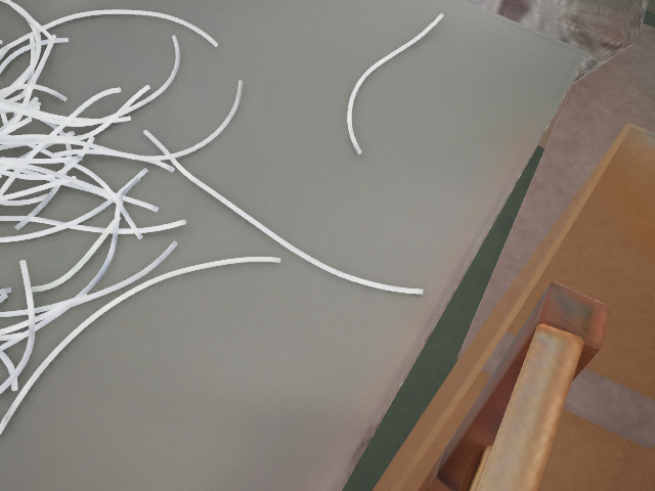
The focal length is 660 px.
Operator: The wooden chair near (x=491, y=460) to the long thin white strip near (x=251, y=220), how far?
Robot: 36.9 cm
Operator: From the camera, how far is point (x=581, y=280)?
Robot: 105.0 cm
Operator: Is the wooden chair near (x=491, y=460) more than 50 cm from where the picture was taken?
Robot: No
Operator: Okay, how far behind the long thin white strip near (x=251, y=220) does point (x=643, y=307) sit?
Robot: 43.6 cm
Operator: Between point (x=542, y=303) and point (x=55, y=117), which is at greater depth?
Robot: Point (x=55, y=117)
Operator: Find the distance between point (x=643, y=307) and point (x=55, y=117).
Robot: 87.7 cm
Operator: Please determine whether point (x=613, y=349) is closer to the camera than point (x=450, y=485).
Robot: No
Operator: Could you estimate how far point (x=560, y=285) is from the camera?
Robot: 33.7 cm
